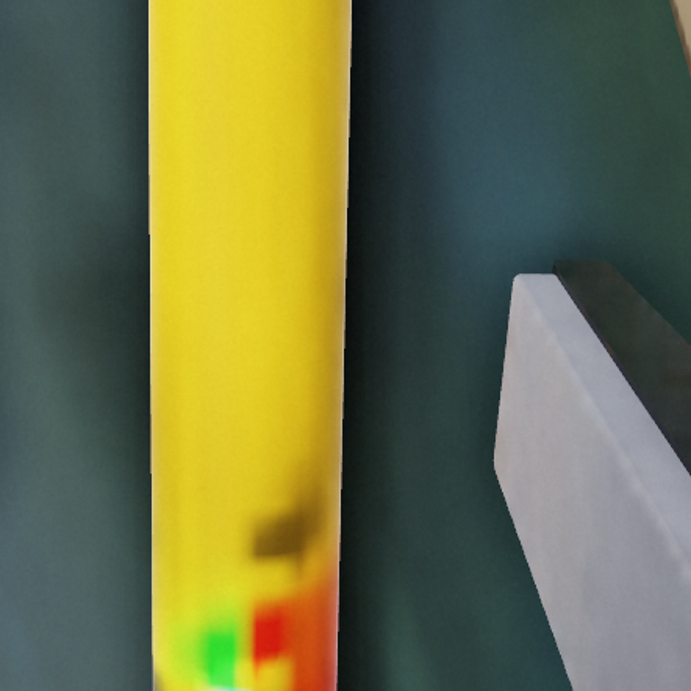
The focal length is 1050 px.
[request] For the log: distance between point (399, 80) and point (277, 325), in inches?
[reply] Roughly 1 in
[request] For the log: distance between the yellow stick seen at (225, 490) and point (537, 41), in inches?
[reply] Roughly 2 in
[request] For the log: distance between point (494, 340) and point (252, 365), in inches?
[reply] Roughly 1 in
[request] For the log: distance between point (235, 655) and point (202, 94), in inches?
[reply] Roughly 2 in
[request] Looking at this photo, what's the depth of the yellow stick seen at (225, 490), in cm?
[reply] Roughly 9 cm
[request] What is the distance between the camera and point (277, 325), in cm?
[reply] Roughly 8 cm
